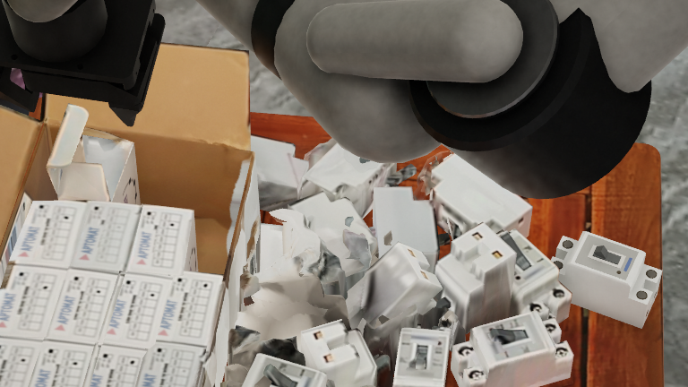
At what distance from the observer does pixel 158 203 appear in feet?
4.411

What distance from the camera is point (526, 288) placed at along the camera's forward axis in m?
1.265

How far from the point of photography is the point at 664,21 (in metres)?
0.787

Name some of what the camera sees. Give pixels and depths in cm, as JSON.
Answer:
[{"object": "white circuit breaker", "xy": [491, 365], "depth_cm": 122.4}, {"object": "small empty white box", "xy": [107, 177], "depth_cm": 132.4}]

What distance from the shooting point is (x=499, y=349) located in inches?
48.48

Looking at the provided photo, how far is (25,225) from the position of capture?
1.246 metres

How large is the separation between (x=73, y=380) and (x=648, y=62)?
19.56 inches

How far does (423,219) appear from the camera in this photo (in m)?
1.310

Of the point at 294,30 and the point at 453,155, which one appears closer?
the point at 294,30

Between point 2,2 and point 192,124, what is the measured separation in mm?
186

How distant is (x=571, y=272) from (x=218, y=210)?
0.248 metres

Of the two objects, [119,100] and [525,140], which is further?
[119,100]

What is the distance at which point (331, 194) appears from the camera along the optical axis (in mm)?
1324

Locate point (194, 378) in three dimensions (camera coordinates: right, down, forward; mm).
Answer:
(-90, 111, 1168)

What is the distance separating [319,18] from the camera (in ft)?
2.763

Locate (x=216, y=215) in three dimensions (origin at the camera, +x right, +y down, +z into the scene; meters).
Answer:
(-0.088, 0.015, 1.344)

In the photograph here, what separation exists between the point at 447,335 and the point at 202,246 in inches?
7.67

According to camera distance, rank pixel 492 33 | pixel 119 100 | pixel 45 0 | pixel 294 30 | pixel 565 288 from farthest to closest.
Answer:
pixel 565 288 → pixel 119 100 → pixel 45 0 → pixel 294 30 → pixel 492 33
